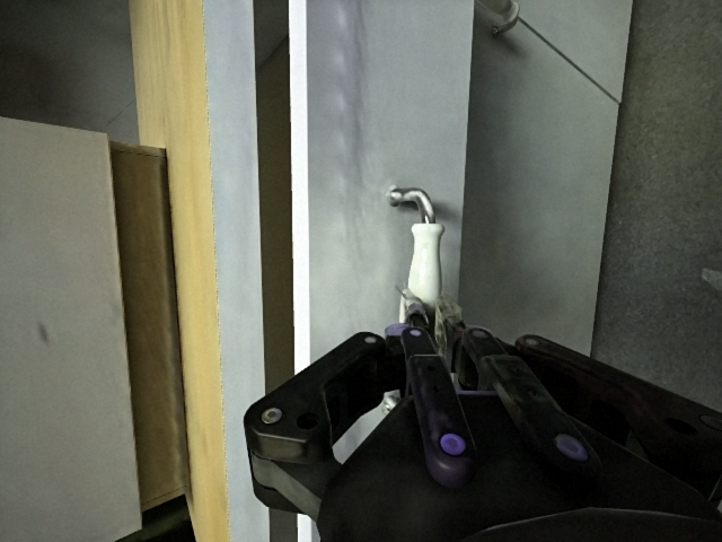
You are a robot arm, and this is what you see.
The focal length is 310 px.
What distance is the spot at [169, 134] from the camera at, in m? Number only. Answer: 0.295
What distance is the spot at [230, 512] from the camera at, in m? Number only. Answer: 0.206
What distance is the spot at [112, 482] from the camera at, in m? Number only. Answer: 0.292
